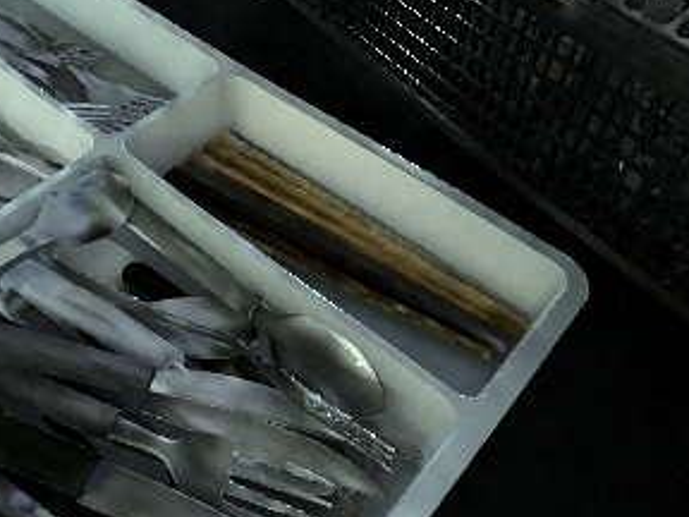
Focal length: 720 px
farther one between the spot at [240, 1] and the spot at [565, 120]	The spot at [240, 1]
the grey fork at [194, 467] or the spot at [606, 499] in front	The grey fork at [194, 467]
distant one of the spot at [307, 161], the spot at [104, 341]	The spot at [307, 161]
